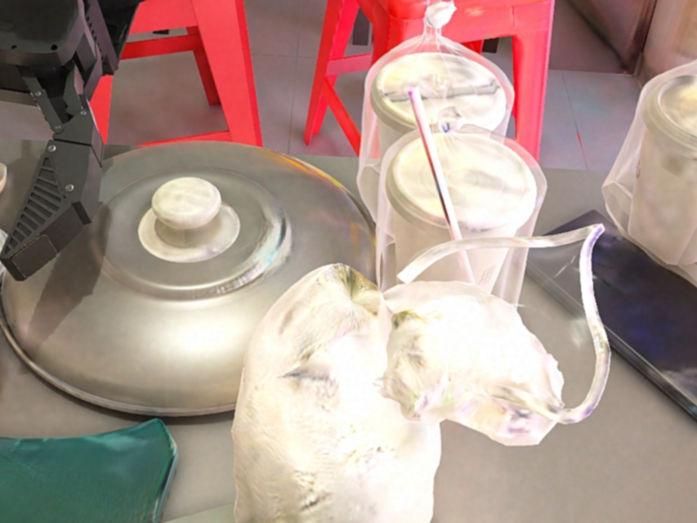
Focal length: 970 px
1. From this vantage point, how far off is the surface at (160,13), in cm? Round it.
Looks like 150 cm.
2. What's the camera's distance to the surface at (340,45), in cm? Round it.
I'd estimate 184 cm.
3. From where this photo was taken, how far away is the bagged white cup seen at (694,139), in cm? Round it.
The depth is 55 cm.
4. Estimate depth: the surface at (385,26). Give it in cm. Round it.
The depth is 152 cm.
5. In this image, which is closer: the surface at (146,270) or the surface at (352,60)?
The surface at (146,270) is closest.
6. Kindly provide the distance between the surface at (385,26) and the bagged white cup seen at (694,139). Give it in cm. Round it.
roughly 102 cm
